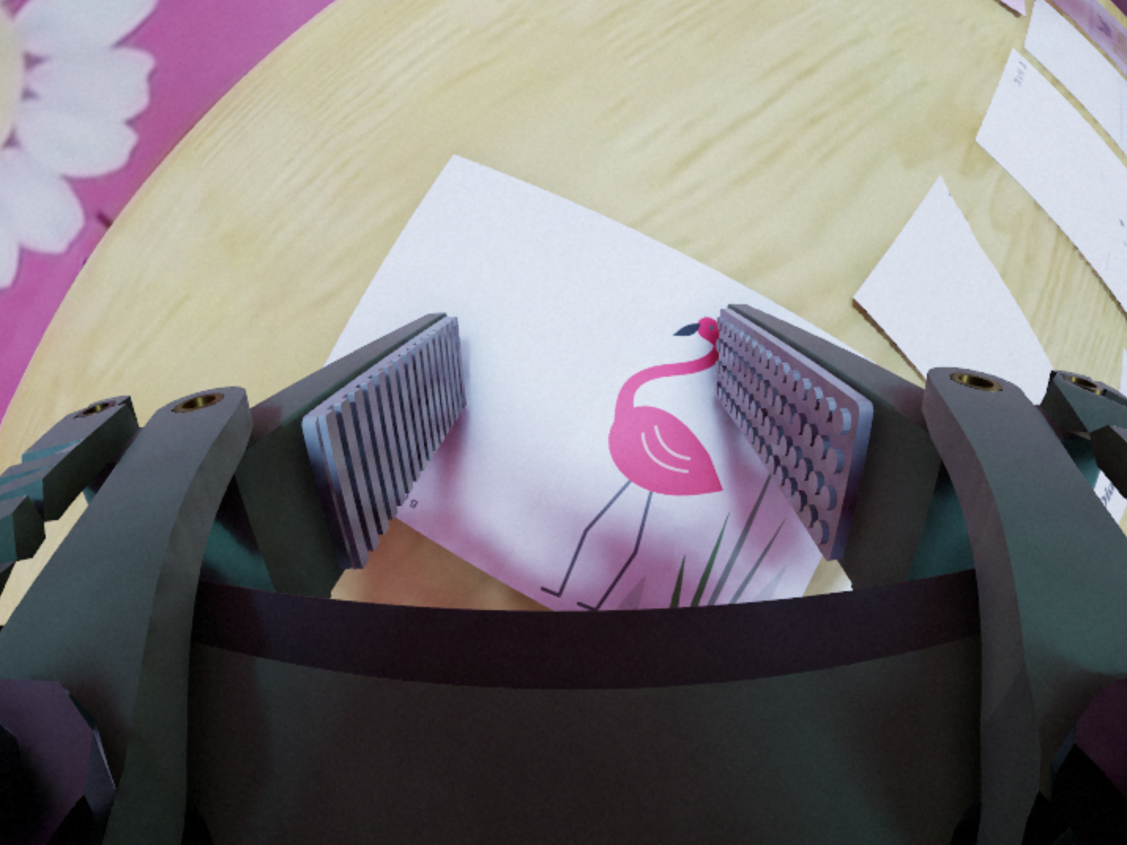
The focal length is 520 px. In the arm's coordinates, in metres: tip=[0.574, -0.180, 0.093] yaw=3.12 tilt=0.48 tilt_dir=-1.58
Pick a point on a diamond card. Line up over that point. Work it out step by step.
Diamond card: pixel (1074, 189)
Spot straight below the gripper: (588, 357)
Gap right in the picture ≈ 0.203 m
Gap up in the picture ≈ 0.073 m
Picture right, in the arm's axes = (cos(yaw), sin(yaw)) = (cos(3.12), sin(3.12)) = (-1.000, 0.022)
Picture up, in the arm's axes = (-sin(yaw), cos(yaw)) = (-0.022, -1.000)
Move = gap right · picture right + gap up · picture up = 0.203 · (-1.000, 0.022) + 0.073 · (-0.022, -1.000) = (-0.205, -0.069) m
Goal = tip + move = (0.574, -0.180) + (-0.205, -0.069) = (0.369, -0.249) m
Length of the move = √((-0.205)² + (-0.069)²) = 0.216 m
Lined up before the move (within 0.02 m)? 0.216 ≥ 0.02, so no
